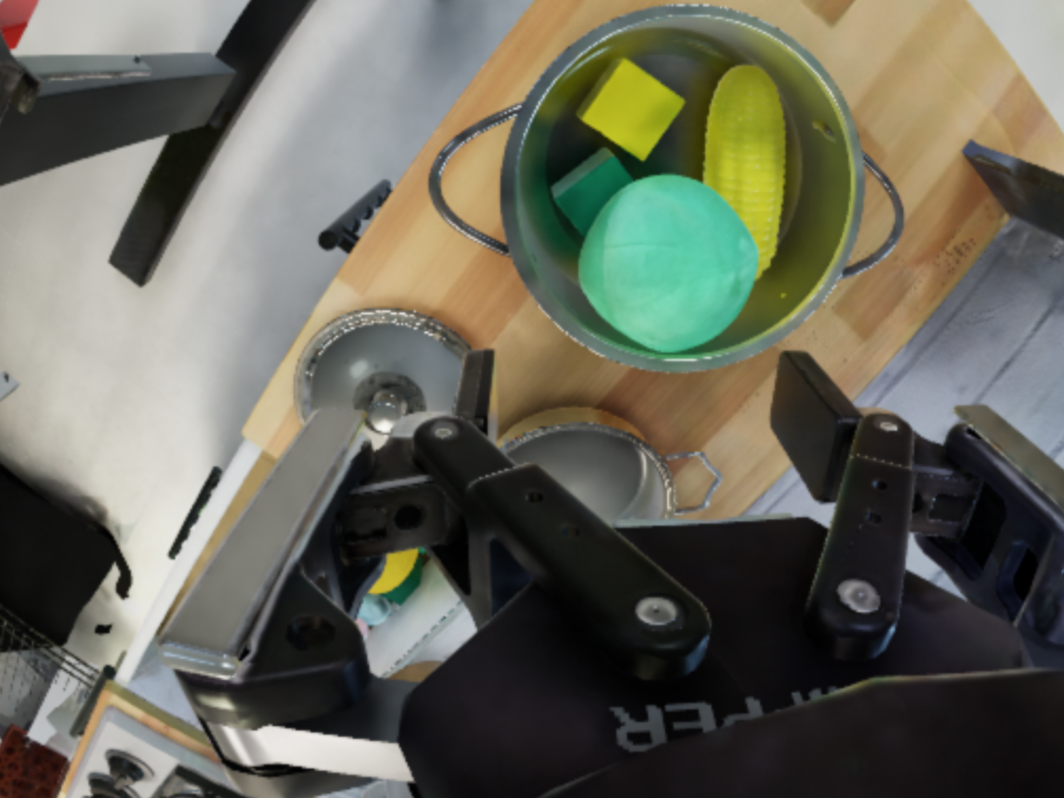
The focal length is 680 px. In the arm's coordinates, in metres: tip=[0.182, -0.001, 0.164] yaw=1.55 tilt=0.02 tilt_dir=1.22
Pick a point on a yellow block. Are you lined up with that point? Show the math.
Yellow block: at (636, 117)
Where the gripper would land: (605, 284)
Error right in the picture ~ 0.014 m
Error up in the picture ~ 0.055 m
Picture right, in the arm's axes = (cos(yaw), sin(yaw)) = (cos(1.55), sin(1.55)) = (0.021, 1.000)
Picture up, in the arm's axes = (-sin(yaw), cos(yaw)) = (-1.000, 0.021)
Move = error right * picture right + error up * picture up = 0.014 * (0.021, 1.000) + 0.055 * (-1.000, 0.021) = (-0.055, 0.015) m
New position = tip + move = (0.182, -0.001) + (-0.055, 0.015) = (0.127, 0.014) m
Length of the move = sqrt((-0.055)**2 + 0.015**2) = 0.057 m
Lined up (within 0.02 m)? 0.057 >= 0.02, so no
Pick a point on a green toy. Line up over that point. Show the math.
Green toy: at (687, 273)
Where the gripper would land: (605, 284)
Error right in the picture ~ 0.025 m
Error up in the picture ~ 0.009 m
Picture right, in the arm's axes = (cos(yaw), sin(yaw)) = (cos(1.55), sin(1.55)) = (0.021, 1.000)
Picture up, in the arm's axes = (-sin(yaw), cos(yaw)) = (-1.000, 0.021)
Move = error right * picture right + error up * picture up = 0.025 * (0.021, 1.000) + 0.009 * (-1.000, 0.021) = (-0.008, 0.025) m
New position = tip + move = (0.182, -0.001) + (-0.008, 0.025) = (0.174, 0.024) m
Length of the move = sqrt((-0.008)**2 + 0.025**2) = 0.026 m
Lined up before moving (within 0.02 m)? 0.026 >= 0.02, so no
